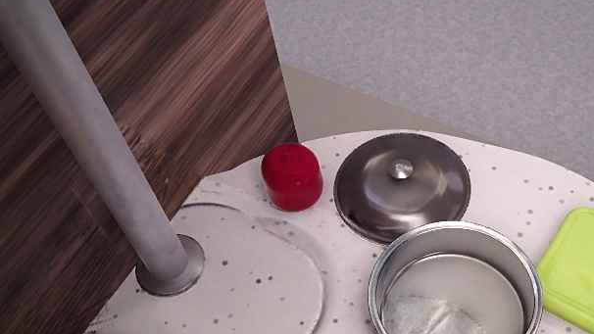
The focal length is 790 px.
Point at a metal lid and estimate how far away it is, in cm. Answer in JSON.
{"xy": [383, 186], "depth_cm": 52.4}
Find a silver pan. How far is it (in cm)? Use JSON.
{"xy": [457, 273], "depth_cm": 49.3}
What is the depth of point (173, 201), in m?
0.528
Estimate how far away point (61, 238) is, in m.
0.438
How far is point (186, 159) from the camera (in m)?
0.525
